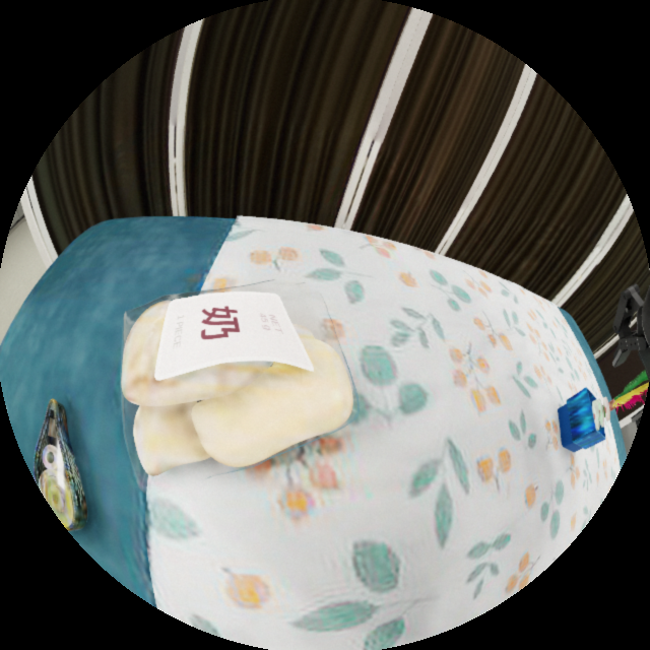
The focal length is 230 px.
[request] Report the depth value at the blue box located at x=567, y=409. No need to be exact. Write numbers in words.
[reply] Fifteen centimetres
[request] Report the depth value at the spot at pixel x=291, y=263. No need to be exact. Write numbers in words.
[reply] Twenty centimetres
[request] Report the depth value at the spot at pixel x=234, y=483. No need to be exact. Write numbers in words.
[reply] Nine centimetres
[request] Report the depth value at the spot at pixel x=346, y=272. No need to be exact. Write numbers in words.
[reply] Twenty-two centimetres
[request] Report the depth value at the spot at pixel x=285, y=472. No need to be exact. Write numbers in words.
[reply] Ten centimetres
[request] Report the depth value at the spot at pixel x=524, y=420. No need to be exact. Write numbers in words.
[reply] Fifteen centimetres
